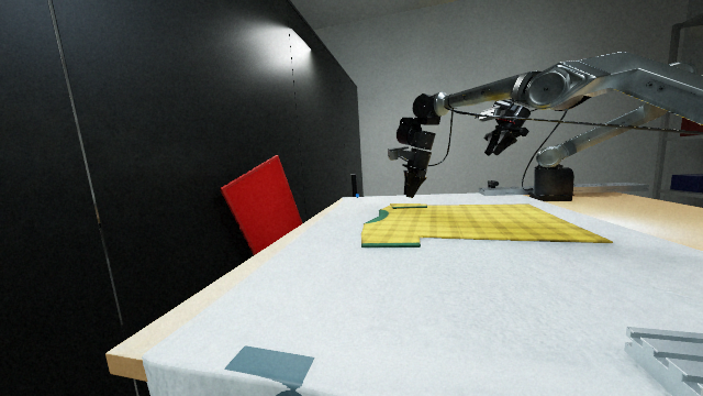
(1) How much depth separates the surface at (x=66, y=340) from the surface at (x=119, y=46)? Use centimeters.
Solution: 8.9
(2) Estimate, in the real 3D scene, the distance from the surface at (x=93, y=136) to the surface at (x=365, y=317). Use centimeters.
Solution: 60.9
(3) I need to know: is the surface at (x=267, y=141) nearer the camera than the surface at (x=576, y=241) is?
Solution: no
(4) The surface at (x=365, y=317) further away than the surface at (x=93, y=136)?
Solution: no
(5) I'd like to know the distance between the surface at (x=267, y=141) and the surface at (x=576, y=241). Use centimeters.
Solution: 101.4
